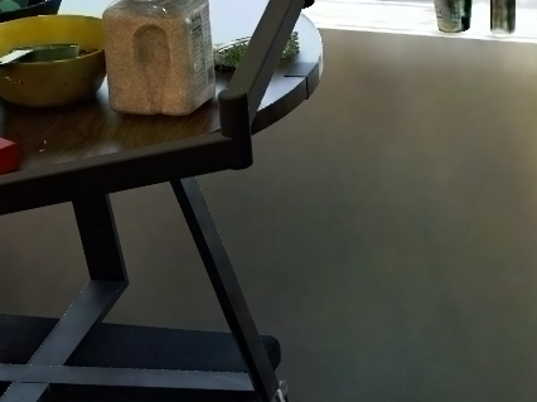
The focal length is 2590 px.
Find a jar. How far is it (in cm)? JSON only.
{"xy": [143, 66], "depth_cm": 290.8}
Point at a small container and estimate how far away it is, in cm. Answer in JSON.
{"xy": [498, 14], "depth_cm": 367.6}
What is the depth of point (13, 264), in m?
4.149
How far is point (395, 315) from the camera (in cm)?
389.9
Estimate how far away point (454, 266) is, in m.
3.830
